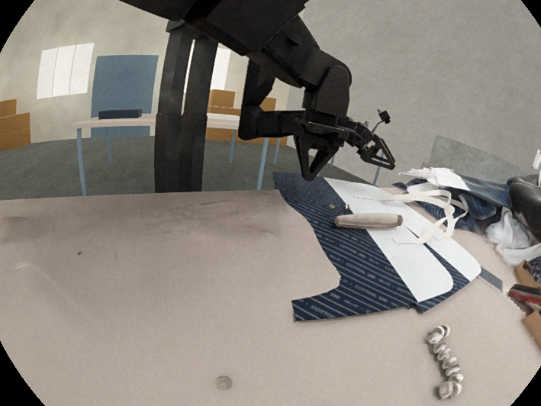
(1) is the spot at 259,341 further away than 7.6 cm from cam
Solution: Yep
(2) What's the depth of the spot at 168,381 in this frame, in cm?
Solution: 10.6 cm
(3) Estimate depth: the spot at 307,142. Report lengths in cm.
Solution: 32.1 cm
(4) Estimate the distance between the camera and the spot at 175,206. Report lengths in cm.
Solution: 35.0 cm
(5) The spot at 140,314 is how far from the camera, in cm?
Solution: 15.3 cm
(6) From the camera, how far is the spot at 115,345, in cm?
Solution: 11.7 cm
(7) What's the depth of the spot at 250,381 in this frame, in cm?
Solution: 12.2 cm
